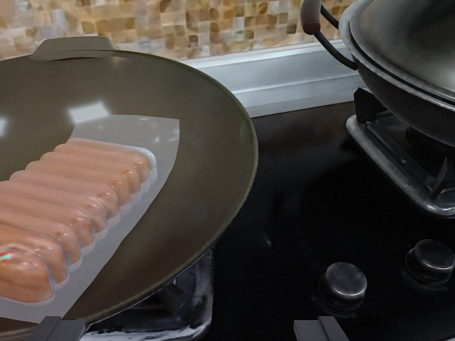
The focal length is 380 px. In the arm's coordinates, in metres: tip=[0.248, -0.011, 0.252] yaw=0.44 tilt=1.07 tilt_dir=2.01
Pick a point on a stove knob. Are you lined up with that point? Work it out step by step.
Stove knob: at (347, 281)
Where the gripper would land, going straight down: below the image
Error right in the image ≈ 0.145 m
Error up in the image ≈ 0.153 m
Image right, in the arm's axes = (cos(yaw), sin(yaw)) = (cos(0.44), sin(0.44)) = (0.905, 0.426)
Image up, in the arm's axes = (-sin(yaw), cos(yaw)) = (-0.426, 0.905)
Move = error right · image right + error up · image up = 0.145 · (0.905, 0.426) + 0.153 · (-0.426, 0.905) = (0.066, 0.200) m
New position = tip + move = (0.248, -0.011) + (0.066, 0.200) = (0.314, 0.189) m
Distance to move = √(0.066² + 0.200²) = 0.211 m
Lined up (within 0.02 m)? 0.211 ≥ 0.02, so no
